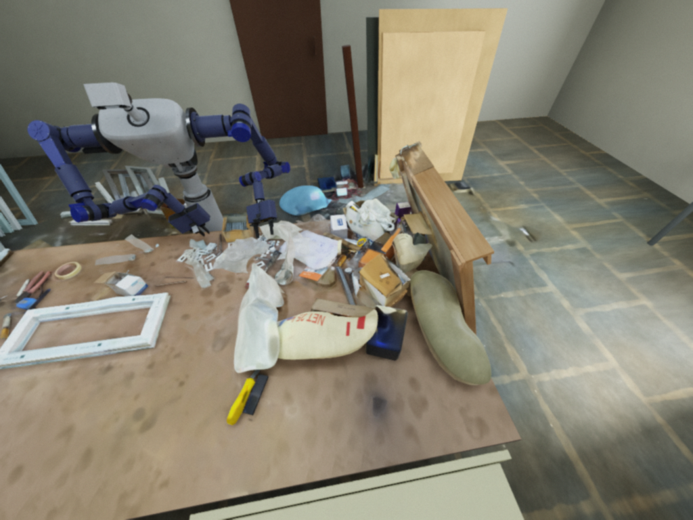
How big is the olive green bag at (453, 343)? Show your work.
Physical size ~ 44.6 cm
Edges: (417, 271), (475, 385)
Size in the image = sqrt((475 - 417)**2 + (385 - 271)**2) = 128 px
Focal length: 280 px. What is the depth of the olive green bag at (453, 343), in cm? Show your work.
Depth = focal length * physical size / size in the image = 280 * 44.6 / 128 = 97.6 cm
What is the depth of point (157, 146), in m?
1.249
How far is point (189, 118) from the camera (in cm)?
122.2
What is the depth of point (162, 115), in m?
1.188
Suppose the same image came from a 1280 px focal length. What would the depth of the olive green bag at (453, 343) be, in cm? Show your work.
Depth = focal length * physical size / size in the image = 1280 * 44.6 / 128 = 446.0 cm
